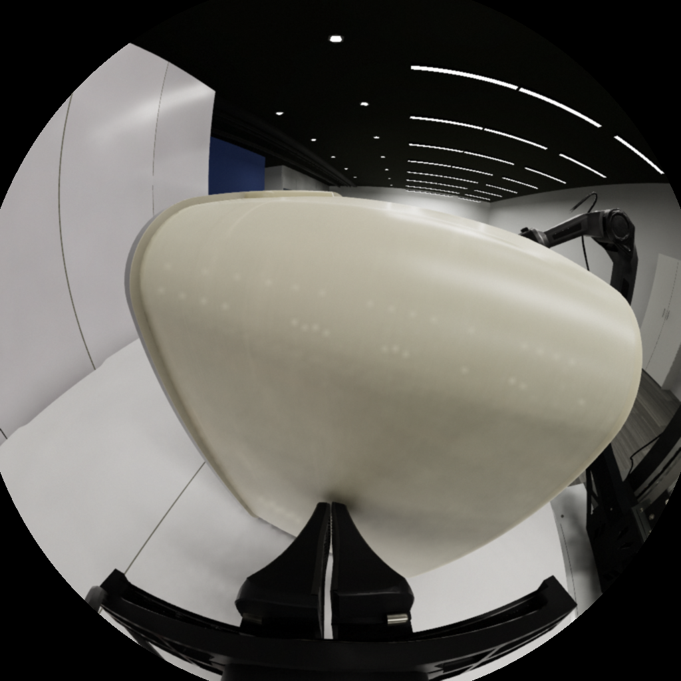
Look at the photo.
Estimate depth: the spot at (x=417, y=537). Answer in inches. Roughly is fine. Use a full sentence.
From where the picture was taken, the spot at (x=417, y=537) is about 4 in away.
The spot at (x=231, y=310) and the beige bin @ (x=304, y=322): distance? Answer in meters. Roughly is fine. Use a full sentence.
The distance of the spot at (x=231, y=310) from the beige bin @ (x=304, y=322) is about 0.03 m.
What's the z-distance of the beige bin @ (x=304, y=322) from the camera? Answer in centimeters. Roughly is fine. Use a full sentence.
Measured from the camera, the beige bin @ (x=304, y=322) is 6 cm away.
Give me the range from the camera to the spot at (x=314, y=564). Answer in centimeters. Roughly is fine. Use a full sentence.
The spot at (x=314, y=564) is at a depth of 6 cm.
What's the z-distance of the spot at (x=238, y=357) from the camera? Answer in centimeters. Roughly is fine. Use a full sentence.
The spot at (x=238, y=357) is at a depth of 8 cm.
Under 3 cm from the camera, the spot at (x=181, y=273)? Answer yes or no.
No
